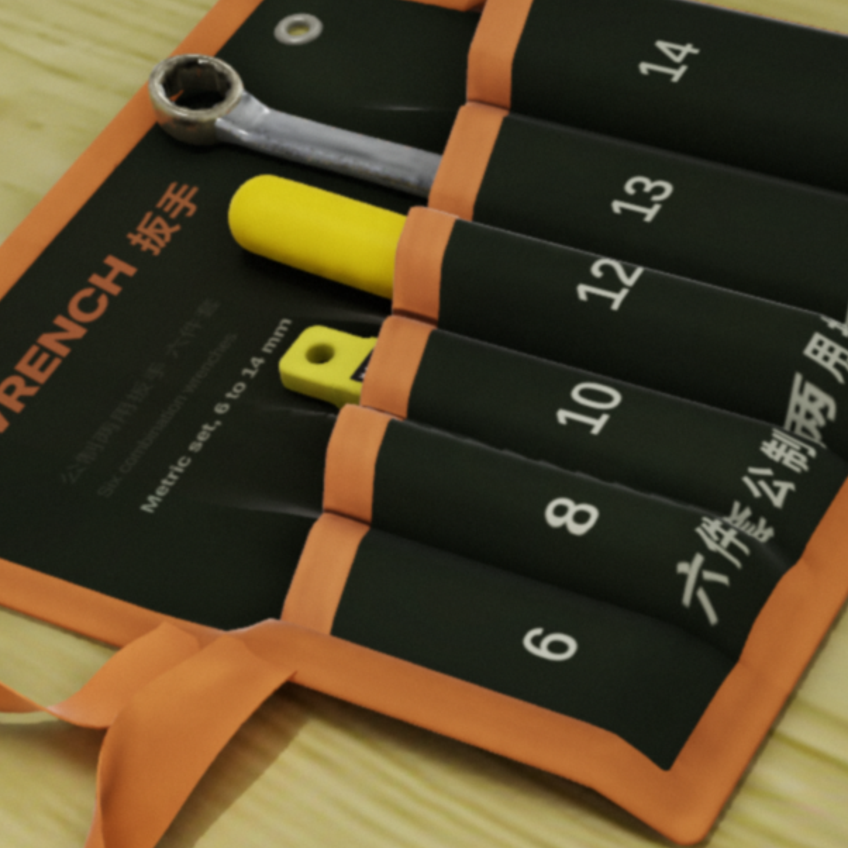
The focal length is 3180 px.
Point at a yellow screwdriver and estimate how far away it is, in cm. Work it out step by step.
Position in the image: (293, 223)
Opposite edges: (305, 270), (330, 193)
Apparent size = √((330 - 305)² + (270 - 193)²) = 81 px
True size ≈ 1.7 cm
Depth = focal length · true size / apparent size = 3180 · 1.7 / 81 = 66.7 cm
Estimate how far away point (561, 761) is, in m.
0.556
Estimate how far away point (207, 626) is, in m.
0.604
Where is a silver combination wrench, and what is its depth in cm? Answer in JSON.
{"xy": [210, 126], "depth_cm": 70.3}
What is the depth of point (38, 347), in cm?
66.9
